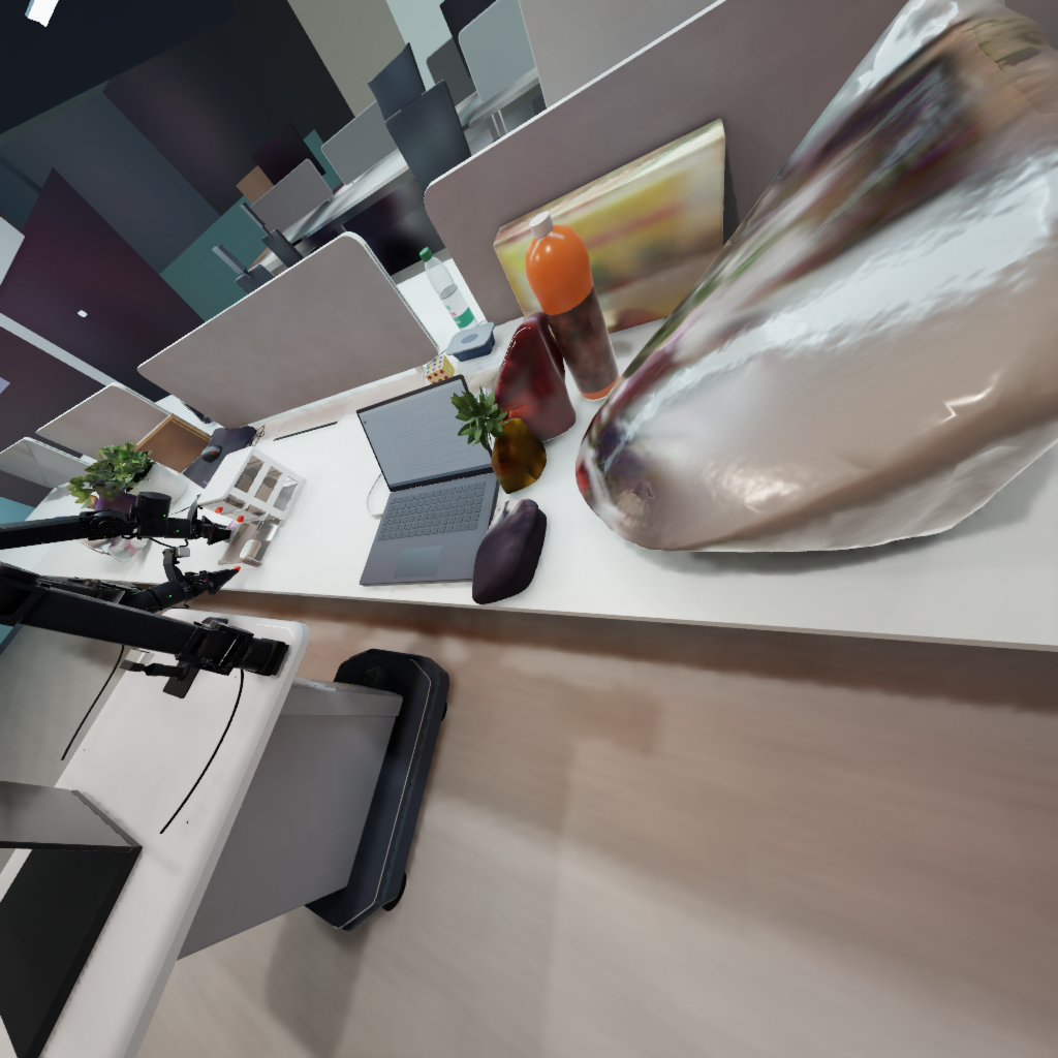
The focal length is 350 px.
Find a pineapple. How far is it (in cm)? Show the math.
Pixel: (516, 447)
Opposite edges: (463, 394), (535, 481)
Size in the image = sqrt((535 - 463)^2 + (481 - 394)^2) = 113 px
Actual size ≈ 20.1 cm
Depth = focal length * actual size / size in the image = 350 * 20.1 / 113 = 62.3 cm
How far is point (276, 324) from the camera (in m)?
0.999
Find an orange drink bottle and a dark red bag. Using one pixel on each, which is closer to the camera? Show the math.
Orange drink bottle: at (571, 283), depth ≈ 50.2 cm
Dark red bag: at (538, 385), depth ≈ 59.0 cm
Compare the depths: 50.2 < 59.0
Closer: orange drink bottle
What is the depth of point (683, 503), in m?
0.381
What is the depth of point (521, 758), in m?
1.140
